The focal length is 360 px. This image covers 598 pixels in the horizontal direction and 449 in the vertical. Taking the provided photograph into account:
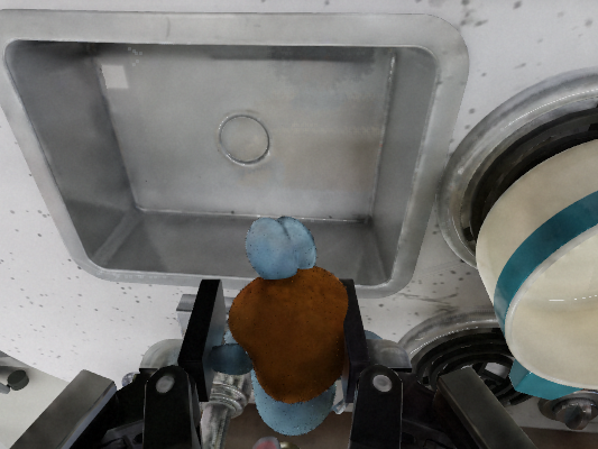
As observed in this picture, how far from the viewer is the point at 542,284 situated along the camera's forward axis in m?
0.230

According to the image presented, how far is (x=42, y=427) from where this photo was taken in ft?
0.267

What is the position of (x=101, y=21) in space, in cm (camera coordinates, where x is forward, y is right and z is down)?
(17.7, -9.7, -9.9)

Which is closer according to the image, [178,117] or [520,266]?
[520,266]

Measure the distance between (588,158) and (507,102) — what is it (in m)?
0.046

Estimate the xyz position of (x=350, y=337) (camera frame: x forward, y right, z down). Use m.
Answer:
(0.111, 0.016, 0.034)

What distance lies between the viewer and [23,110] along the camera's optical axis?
206 millimetres

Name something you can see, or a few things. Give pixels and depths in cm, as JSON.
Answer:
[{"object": "hob knob", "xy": [577, 413], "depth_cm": 32.3}, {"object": "sink", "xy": [268, 91], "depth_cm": 25.8}]

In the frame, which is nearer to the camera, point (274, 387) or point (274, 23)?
point (274, 387)

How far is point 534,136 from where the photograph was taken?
7.10 inches

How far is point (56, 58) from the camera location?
22.3 cm

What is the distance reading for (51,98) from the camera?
0.222m

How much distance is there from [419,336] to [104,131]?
0.289 m

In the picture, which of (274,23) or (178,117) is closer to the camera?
(274,23)

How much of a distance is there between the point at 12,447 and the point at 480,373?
0.316 meters

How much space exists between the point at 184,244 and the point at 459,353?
0.233 metres

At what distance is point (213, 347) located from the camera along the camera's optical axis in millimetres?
119

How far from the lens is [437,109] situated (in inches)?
7.50
